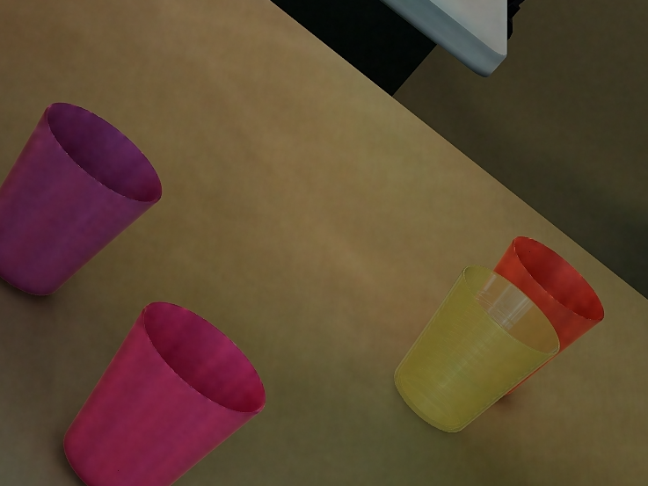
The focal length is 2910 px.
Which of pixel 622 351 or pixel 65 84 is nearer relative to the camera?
pixel 65 84

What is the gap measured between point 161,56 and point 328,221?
0.158m

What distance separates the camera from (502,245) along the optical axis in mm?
2101

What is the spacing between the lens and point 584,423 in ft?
6.373

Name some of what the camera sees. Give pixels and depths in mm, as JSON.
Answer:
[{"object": "yellow plastic cup", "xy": [459, 366], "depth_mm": 1742}, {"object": "pinkish-red plastic cup", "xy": [149, 398], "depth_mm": 1398}, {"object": "purple plastic cup", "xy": [46, 199], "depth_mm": 1509}]

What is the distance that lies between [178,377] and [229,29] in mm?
708

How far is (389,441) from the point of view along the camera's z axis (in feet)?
5.614

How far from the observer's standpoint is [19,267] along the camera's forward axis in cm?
152.9

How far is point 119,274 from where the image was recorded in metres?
1.638

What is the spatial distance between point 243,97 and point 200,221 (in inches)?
8.93

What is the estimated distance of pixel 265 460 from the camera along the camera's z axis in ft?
5.194

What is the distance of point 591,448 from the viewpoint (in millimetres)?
1916

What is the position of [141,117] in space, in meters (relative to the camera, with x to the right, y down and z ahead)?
(-0.115, -0.079, 1.834)

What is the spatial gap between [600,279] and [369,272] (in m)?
0.348

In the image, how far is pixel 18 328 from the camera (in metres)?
1.508

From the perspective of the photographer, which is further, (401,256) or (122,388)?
(401,256)

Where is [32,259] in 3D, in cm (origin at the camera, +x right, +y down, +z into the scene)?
(-15.3, 0.9, 152.6)
